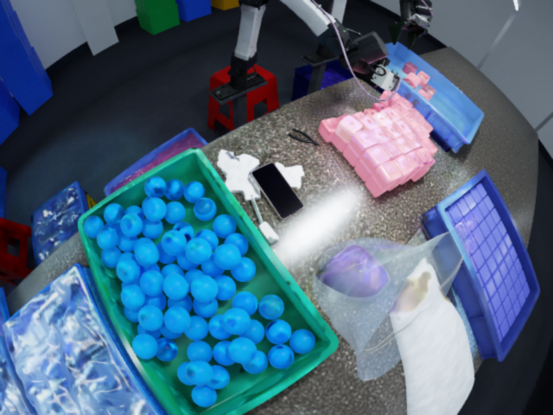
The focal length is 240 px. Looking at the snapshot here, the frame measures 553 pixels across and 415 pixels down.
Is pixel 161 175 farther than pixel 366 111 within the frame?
No

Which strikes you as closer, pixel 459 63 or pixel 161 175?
pixel 161 175

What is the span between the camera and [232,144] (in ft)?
2.275

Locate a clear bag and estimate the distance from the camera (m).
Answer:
(387, 304), 0.297 m

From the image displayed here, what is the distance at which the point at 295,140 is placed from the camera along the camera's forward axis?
0.720m

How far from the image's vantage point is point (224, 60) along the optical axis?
6.529 ft

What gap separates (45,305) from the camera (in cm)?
35.0

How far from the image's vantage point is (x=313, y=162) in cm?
69.3

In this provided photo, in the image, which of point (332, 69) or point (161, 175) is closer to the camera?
point (161, 175)

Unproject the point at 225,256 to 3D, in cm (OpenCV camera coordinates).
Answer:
(-10.1, 9.7, 46.3)

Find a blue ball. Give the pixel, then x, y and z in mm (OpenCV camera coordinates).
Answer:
(175, 290), at (-200, 165, 426)

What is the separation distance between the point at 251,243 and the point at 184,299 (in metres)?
0.203

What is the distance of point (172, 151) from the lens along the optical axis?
1.167 metres

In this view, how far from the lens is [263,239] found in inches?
19.55

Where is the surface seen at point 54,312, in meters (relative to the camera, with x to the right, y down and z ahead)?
(-0.524, 0.247, 0.348)

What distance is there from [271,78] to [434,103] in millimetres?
885

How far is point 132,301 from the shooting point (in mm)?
405

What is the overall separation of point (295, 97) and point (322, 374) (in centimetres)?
178.0

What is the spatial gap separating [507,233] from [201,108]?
202.2 cm
